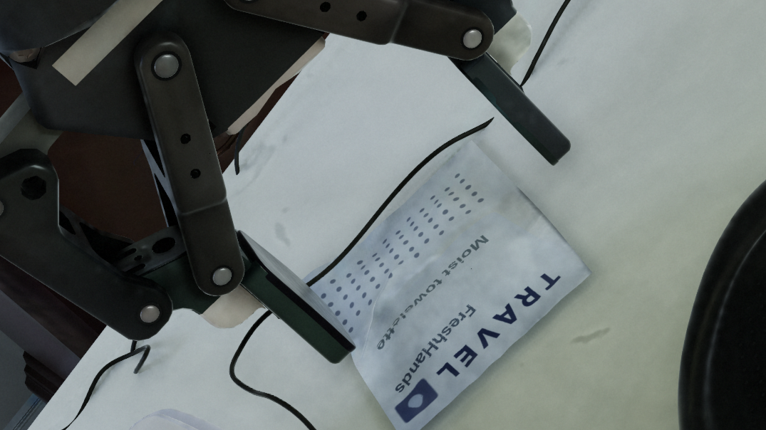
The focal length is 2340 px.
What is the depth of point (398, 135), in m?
0.634
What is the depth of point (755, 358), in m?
0.423
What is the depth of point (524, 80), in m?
0.610
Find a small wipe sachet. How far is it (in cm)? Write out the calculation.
Position in the image: (405, 315)
Edge pixels: (356, 366), (534, 204)
Span in pixels = sqrt((534 - 356)^2 + (366 - 204)^2) = 241 px
Physical span ≈ 6.0 cm
Distance = focal length * physical span / span in pixels = 2340 * 6.0 / 241 = 58.3 cm
